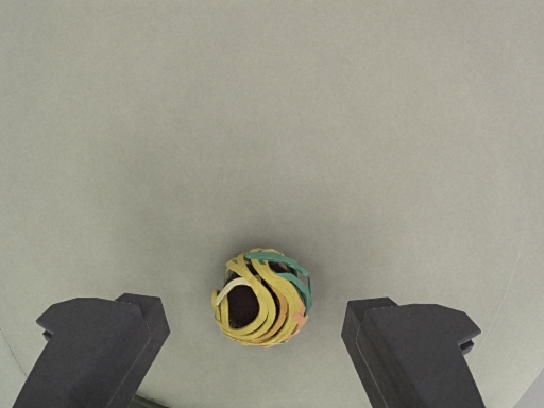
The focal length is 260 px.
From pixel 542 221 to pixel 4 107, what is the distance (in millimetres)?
324

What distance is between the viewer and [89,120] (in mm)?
91

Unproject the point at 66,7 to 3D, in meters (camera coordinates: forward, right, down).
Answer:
(0.077, -0.108, -0.103)

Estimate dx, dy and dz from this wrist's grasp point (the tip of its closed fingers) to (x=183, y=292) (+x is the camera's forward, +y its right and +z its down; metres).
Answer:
(0.025, -0.033, 0.002)

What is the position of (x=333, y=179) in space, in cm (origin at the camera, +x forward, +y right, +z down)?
(9.1, 2.2, -0.9)

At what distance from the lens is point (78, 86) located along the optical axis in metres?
0.087

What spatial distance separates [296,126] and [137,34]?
78 millimetres

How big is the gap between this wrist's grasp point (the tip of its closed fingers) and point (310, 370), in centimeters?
6.4

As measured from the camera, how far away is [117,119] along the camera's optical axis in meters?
0.090

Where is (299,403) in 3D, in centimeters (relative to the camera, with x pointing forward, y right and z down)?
(12.1, 1.6, 11.7)

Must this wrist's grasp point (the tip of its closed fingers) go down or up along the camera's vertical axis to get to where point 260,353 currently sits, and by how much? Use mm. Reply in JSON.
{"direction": "down", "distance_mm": 36}

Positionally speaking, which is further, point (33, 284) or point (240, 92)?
point (33, 284)

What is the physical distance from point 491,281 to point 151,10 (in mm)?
206

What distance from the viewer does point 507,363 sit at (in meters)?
0.113

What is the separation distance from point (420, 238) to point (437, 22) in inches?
3.62

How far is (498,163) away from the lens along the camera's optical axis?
0.277ft

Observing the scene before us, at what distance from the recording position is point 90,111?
9.0cm

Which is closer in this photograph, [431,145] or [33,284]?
[431,145]

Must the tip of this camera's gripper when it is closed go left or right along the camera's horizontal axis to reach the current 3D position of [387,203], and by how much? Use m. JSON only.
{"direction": "right", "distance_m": 0.050}

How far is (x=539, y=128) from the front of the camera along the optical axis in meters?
0.078

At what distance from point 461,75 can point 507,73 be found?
0.033m

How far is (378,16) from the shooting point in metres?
0.075

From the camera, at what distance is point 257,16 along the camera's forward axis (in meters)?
0.079

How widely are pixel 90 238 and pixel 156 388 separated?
10.6 cm
